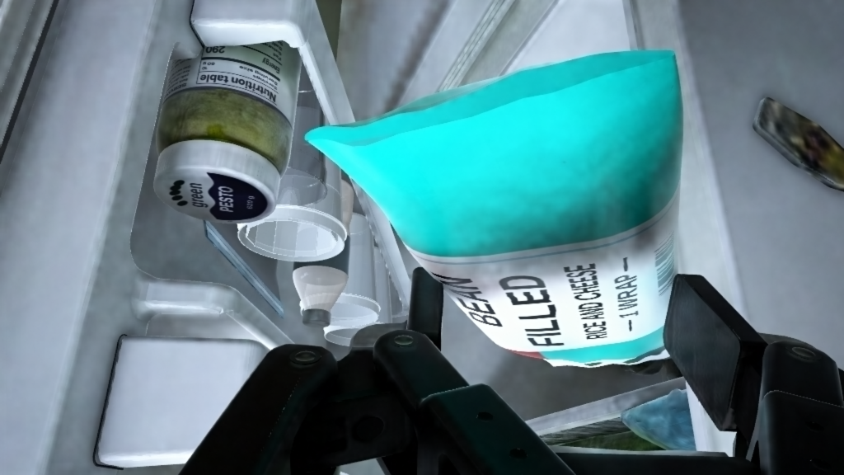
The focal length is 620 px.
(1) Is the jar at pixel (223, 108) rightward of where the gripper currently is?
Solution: no
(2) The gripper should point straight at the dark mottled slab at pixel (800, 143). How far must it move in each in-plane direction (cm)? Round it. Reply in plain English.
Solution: The lateral and vertical move bringing the gripper in line with the dark mottled slab at pixel (800, 143) is 17 cm right and 0 cm up.
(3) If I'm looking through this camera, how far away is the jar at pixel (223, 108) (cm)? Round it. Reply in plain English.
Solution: The camera depth at the jar at pixel (223, 108) is 36 cm.
